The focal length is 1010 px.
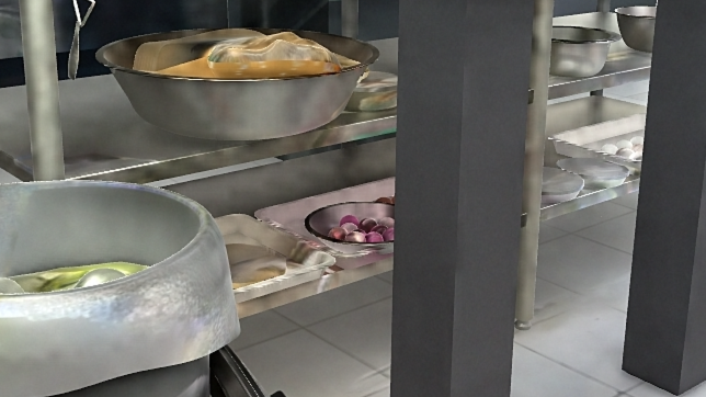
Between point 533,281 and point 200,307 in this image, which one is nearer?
point 200,307

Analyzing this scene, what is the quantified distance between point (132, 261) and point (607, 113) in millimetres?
1925

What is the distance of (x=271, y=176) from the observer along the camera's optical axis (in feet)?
7.540

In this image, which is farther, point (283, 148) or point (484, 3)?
point (283, 148)

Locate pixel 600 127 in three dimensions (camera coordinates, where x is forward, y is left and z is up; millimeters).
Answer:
(2610, -646, 185)

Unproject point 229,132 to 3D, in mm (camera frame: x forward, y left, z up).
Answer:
(1544, 187, 101)

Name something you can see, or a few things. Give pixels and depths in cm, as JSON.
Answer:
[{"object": "grey bin", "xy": [36, 361], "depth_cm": 95.6}]

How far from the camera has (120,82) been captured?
159.6cm

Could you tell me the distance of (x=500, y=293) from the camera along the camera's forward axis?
4.819 feet

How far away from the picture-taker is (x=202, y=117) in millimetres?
1530

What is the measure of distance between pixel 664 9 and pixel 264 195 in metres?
0.910

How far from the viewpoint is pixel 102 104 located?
1822 millimetres

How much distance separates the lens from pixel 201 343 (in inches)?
42.55

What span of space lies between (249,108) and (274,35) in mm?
117

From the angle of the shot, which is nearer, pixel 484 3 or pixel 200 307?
pixel 200 307

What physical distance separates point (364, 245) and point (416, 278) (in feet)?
1.036

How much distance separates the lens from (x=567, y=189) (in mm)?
2129

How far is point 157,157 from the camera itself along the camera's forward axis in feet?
4.969
